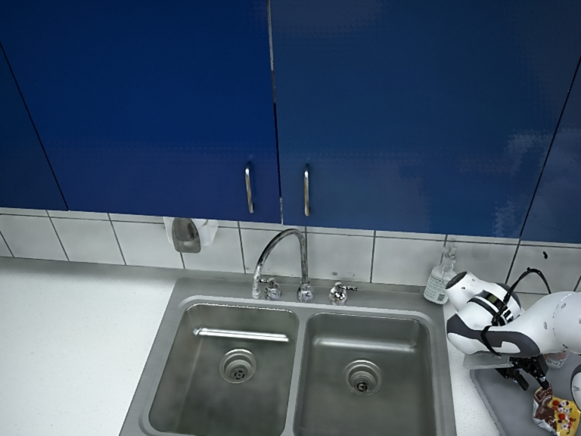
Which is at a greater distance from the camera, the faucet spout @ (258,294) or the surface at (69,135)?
faucet spout @ (258,294)
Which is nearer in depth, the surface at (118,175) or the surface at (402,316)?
surface at (118,175)
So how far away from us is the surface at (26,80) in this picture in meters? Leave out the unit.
0.94
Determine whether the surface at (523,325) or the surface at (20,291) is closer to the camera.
surface at (523,325)
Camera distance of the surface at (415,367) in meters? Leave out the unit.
1.62
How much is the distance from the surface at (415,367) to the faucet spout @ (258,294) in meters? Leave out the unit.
0.56
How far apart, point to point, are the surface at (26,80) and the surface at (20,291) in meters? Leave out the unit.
1.02
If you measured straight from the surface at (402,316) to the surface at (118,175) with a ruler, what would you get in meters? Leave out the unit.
0.95
